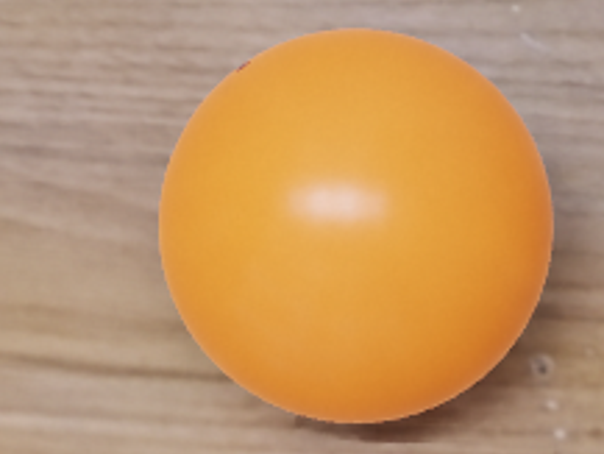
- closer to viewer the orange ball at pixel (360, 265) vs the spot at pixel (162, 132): The orange ball at pixel (360, 265)
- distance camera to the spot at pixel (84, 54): 38.8 cm
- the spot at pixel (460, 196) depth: 28.9 cm
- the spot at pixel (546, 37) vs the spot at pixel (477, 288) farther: The spot at pixel (546, 37)
